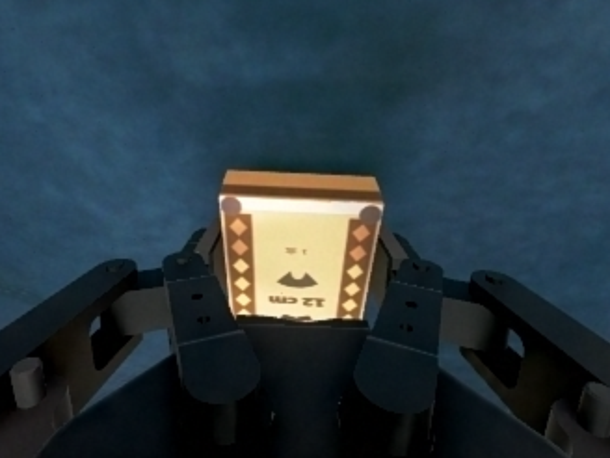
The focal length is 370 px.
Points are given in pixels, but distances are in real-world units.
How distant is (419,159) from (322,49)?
6.3 cm

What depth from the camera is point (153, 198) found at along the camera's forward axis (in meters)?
0.171

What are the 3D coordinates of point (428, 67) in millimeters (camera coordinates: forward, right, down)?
(134, 44, -61)

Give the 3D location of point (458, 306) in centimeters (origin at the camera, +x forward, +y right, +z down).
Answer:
(10.9, 4.1, 1.9)

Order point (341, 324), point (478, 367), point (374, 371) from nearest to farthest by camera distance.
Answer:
point (374, 371) < point (341, 324) < point (478, 367)

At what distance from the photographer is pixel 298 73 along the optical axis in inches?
5.26

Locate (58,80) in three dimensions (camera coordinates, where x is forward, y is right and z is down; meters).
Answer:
(0.132, -0.100, -0.060)

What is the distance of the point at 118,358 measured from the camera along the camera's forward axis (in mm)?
101

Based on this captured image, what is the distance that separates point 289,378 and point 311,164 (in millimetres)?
106

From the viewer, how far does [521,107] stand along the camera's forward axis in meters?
0.146

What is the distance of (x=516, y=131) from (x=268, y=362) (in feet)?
0.449

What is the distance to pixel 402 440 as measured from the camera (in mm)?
57

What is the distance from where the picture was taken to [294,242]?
0.135 metres

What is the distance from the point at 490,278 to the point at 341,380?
5.7 cm

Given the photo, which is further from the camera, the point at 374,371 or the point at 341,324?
the point at 341,324

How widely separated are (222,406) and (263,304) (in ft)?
0.334

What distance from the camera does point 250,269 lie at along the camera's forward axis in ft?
0.469

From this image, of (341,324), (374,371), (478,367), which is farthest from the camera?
(478,367)

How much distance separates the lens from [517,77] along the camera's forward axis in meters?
0.138

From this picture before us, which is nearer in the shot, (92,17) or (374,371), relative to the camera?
(374,371)

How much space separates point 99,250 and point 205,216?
6.7cm

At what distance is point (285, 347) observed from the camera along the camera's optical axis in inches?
3.12
